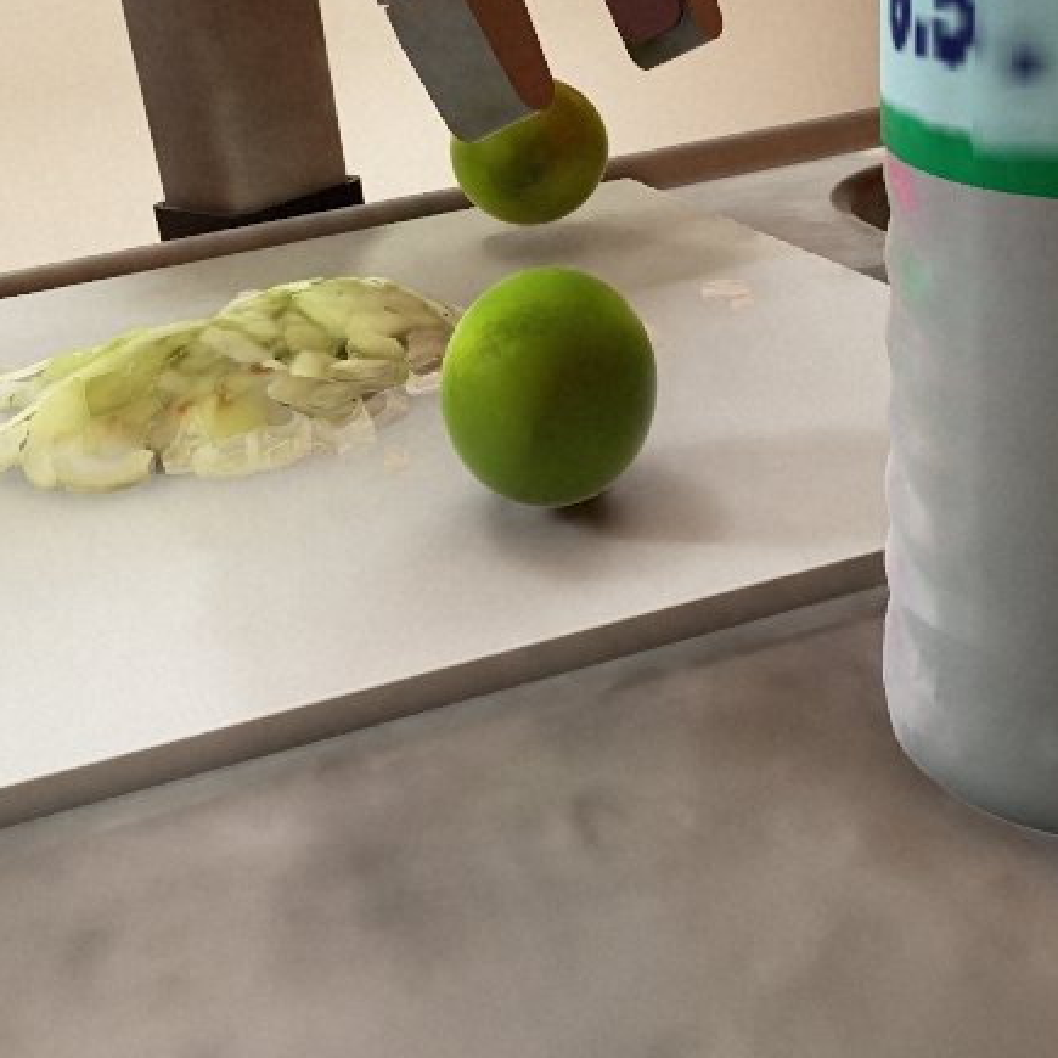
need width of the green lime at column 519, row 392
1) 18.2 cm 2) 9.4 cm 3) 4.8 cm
3
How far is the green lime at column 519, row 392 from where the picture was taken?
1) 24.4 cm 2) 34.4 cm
1
